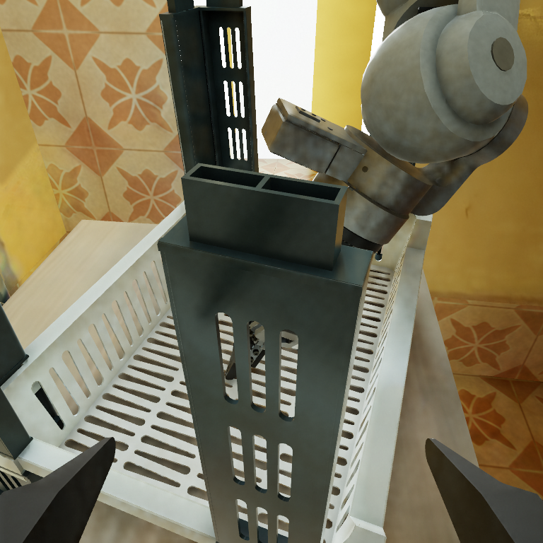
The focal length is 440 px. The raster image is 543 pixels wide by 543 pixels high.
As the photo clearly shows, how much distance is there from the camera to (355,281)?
0.10m

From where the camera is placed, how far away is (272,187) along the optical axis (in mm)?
106

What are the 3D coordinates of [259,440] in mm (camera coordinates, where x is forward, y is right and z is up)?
(372, -10, -143)

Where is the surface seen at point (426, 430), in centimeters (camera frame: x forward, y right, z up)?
(38.7, 13.7, -14.0)

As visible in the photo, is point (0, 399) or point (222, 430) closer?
point (222, 430)

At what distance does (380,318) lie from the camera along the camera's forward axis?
19.24 inches

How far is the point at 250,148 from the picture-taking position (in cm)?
55.9

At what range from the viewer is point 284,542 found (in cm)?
23.3

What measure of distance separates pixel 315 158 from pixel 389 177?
5.0cm

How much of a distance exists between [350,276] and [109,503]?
0.789ft

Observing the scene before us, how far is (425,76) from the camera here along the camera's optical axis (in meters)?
0.25

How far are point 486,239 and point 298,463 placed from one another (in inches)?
43.07

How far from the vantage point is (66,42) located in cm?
113.7

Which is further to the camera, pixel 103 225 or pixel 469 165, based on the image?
pixel 103 225

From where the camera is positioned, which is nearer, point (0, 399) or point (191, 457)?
point (0, 399)

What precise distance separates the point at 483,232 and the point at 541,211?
0.13 metres

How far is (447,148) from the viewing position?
27.5cm
